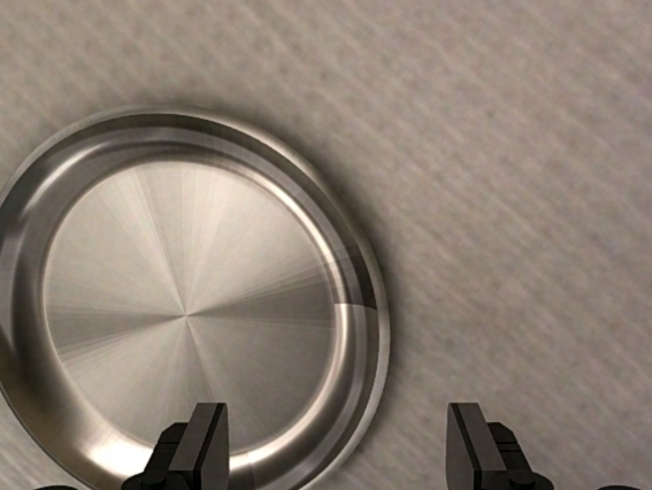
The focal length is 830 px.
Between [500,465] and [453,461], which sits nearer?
[500,465]

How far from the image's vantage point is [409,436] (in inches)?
10.67

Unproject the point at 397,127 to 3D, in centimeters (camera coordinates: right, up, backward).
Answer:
(2.1, 3.5, -25.1)

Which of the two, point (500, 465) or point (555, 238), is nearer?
point (500, 465)

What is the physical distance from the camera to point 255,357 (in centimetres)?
27.5

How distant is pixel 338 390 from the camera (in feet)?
0.88

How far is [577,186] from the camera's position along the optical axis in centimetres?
24.4

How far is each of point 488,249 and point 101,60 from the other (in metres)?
0.14

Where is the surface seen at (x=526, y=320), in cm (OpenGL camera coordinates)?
(6.2, -2.3, -25.5)

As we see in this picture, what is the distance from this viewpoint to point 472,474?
16.7 centimetres

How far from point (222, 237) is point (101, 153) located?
0.05 metres

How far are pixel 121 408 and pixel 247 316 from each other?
60mm

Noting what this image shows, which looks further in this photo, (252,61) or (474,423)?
(252,61)

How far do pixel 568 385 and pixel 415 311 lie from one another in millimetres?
53

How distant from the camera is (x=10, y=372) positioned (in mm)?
285

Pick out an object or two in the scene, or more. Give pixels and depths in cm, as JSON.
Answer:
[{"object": "round silver container", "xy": [116, 277], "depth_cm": 27.9}]

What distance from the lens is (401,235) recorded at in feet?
0.84

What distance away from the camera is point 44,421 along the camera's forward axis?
0.29 metres
